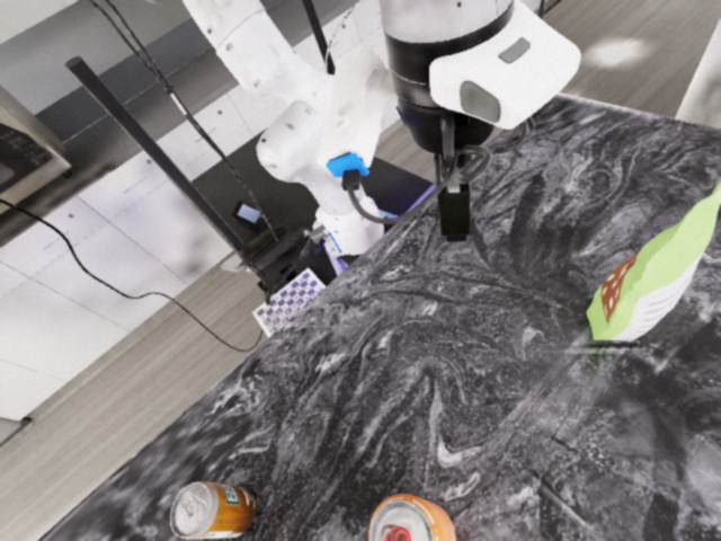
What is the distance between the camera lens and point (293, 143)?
0.636 metres

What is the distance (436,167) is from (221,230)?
2.891ft

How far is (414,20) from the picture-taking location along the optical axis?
0.710ft

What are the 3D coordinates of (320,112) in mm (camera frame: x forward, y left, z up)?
(660, 74, 294)

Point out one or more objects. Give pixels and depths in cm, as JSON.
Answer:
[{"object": "small brown can", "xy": [214, 519], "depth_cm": 41.3}, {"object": "green snack bag", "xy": [658, 267], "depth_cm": 35.0}]

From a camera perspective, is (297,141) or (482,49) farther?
(297,141)

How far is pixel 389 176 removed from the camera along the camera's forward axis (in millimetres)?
1175

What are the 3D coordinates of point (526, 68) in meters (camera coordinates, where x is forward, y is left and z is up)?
(0.219, -0.103, 0.125)

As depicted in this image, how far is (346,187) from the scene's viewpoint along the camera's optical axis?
26.5cm

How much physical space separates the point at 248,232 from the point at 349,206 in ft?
1.723

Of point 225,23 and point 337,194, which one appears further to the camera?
point 337,194

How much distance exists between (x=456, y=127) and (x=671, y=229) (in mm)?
267

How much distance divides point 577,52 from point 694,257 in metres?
0.286

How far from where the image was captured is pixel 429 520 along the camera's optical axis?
0.305 meters

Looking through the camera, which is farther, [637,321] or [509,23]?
[637,321]

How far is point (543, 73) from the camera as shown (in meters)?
0.217

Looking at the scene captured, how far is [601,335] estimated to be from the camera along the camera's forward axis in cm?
46.9

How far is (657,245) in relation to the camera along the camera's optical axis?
1.209 feet
